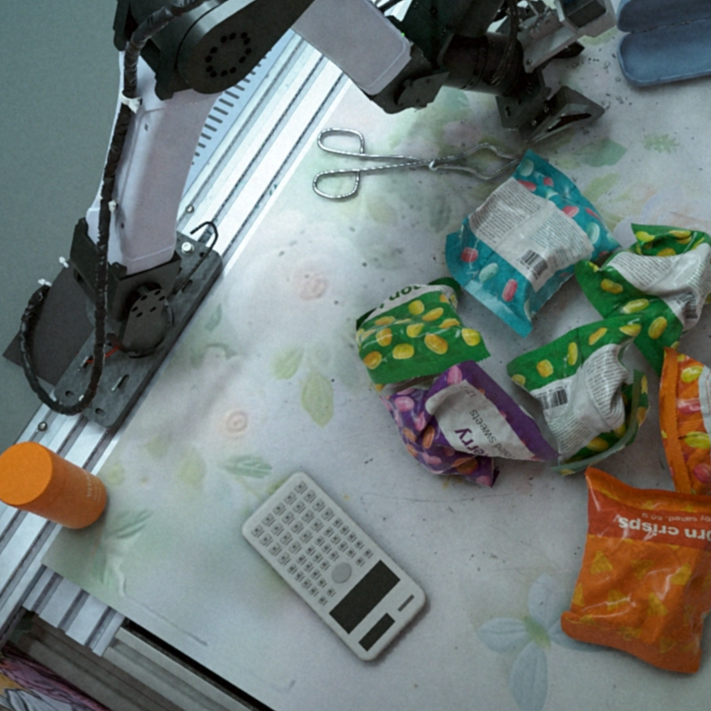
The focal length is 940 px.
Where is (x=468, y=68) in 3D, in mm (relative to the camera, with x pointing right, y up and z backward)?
(104, 264, -859)

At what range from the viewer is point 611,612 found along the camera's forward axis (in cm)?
77.1

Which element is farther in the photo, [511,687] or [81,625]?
[81,625]

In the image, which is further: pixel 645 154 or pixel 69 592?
pixel 645 154

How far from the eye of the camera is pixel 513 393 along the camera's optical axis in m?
0.871

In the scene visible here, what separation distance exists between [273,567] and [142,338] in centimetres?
23.9

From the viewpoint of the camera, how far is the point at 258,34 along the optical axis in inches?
23.82

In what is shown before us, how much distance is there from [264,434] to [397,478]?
0.429 ft

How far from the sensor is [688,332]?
2.873 feet

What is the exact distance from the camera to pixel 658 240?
0.849m

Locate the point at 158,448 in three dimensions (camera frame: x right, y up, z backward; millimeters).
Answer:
(-184, -87, -880)

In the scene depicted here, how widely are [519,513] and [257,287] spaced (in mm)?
329

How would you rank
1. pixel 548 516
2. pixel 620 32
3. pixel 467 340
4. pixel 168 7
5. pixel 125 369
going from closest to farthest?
pixel 168 7, pixel 467 340, pixel 548 516, pixel 125 369, pixel 620 32

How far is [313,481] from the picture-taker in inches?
33.45

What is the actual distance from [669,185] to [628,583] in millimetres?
393

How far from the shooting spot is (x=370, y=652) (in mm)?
802

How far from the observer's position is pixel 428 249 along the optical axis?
0.920 metres

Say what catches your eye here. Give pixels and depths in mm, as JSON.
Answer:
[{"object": "green snack bag", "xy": [592, 359], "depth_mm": 791}, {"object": "orange snack bag", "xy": [655, 616], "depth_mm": 760}, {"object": "purple snack bag", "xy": [444, 436], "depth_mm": 792}, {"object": "teal snack bag", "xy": [552, 237], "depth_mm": 851}]
